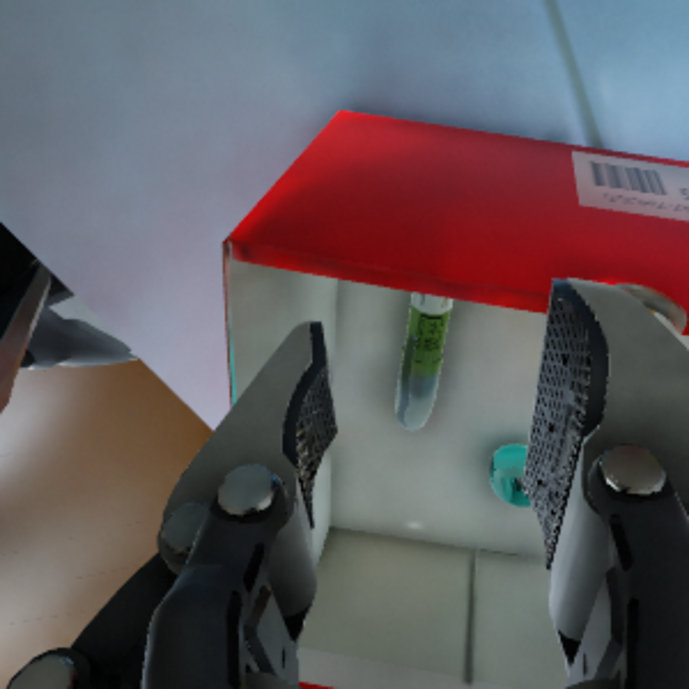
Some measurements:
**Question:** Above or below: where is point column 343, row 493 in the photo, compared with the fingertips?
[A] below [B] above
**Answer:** A

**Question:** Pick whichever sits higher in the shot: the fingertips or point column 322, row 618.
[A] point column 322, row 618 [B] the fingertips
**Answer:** B

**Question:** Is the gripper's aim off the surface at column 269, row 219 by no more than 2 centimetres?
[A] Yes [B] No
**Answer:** B

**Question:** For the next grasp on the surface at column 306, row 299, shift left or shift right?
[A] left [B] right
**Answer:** A

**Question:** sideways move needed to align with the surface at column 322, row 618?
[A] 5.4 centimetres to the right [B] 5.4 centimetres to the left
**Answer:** B

